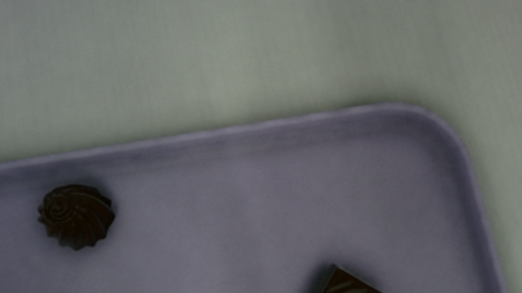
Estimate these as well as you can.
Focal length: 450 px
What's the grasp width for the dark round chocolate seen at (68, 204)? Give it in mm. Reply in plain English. 30 millimeters wide.
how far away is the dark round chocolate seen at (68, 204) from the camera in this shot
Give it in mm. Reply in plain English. 186 millimeters.
